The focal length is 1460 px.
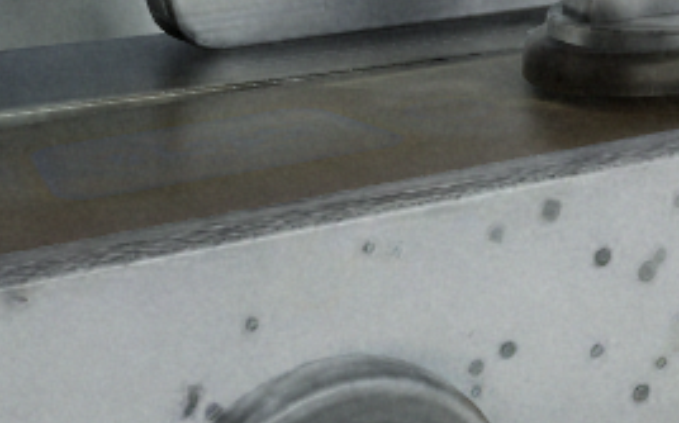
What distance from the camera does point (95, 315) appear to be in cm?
18.3

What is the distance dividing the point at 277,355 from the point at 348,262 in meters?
0.016

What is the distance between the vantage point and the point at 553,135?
244mm

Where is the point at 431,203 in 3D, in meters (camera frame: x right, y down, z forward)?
(0.013, -0.001, 0.201)

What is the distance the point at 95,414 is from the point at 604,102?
0.119 metres

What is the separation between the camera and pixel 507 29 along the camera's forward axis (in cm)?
34.2

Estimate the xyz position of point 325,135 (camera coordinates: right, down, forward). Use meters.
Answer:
(-0.002, -0.013, 0.252)

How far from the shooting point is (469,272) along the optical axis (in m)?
0.206

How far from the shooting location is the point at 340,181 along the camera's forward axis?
225 millimetres

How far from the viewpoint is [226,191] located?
0.730ft

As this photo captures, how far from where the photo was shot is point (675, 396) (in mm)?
228

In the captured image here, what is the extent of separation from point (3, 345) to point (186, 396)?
26 millimetres

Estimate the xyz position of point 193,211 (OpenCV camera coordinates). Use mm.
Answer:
(-21, 0, 213)

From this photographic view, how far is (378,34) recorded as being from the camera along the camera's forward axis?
0.341 m

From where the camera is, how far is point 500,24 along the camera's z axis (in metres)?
0.349

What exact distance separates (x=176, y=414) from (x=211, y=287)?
18mm
